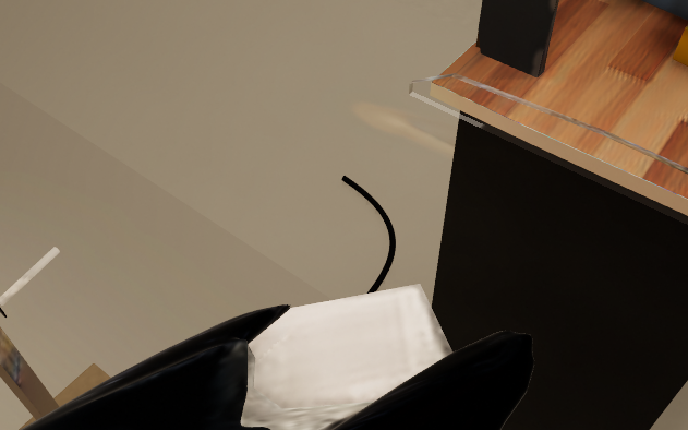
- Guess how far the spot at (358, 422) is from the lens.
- About 28.9 centimeters from the camera.
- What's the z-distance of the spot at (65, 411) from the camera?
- About 28.9 centimeters from the camera.
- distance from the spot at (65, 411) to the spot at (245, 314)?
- Straight line: 8.6 centimeters.
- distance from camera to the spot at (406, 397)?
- Estimated at 29.3 centimeters.
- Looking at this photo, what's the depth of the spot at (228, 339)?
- Its depth is about 30.1 centimeters.
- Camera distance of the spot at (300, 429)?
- I'd estimate 30.1 centimeters.
